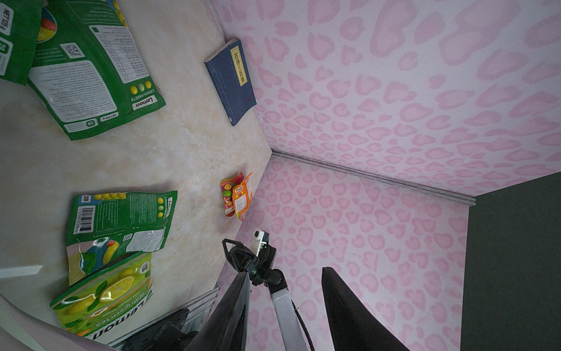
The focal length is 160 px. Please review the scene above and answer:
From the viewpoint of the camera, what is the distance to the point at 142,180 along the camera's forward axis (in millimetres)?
315

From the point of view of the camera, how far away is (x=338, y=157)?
30.80 inches

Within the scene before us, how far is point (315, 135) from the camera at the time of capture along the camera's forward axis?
0.688m

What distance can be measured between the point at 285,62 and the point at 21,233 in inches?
21.89

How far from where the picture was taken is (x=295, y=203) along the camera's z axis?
854mm

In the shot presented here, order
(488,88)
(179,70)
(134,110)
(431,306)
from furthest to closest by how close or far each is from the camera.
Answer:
(431,306), (488,88), (179,70), (134,110)

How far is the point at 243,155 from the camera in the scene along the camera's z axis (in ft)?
2.087

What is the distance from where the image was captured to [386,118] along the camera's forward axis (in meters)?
0.497

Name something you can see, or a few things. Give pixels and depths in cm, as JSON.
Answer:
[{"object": "yellow green snack bag", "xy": [73, 314], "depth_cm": 25.3}, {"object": "dark blue thin book", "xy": [227, 62], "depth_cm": 41.4}]

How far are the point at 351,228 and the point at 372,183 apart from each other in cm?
25.2

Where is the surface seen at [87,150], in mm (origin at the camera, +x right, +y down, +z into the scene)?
(-279, -36, 234)

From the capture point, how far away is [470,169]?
573mm

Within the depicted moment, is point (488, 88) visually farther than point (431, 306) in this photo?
No

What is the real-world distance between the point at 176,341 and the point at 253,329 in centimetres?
38.8

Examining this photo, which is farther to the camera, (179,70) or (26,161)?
(179,70)

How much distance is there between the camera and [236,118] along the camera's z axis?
51.1 cm

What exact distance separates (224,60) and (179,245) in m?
0.505

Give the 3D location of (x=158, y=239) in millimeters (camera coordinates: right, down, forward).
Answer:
(-257, 136, 343)
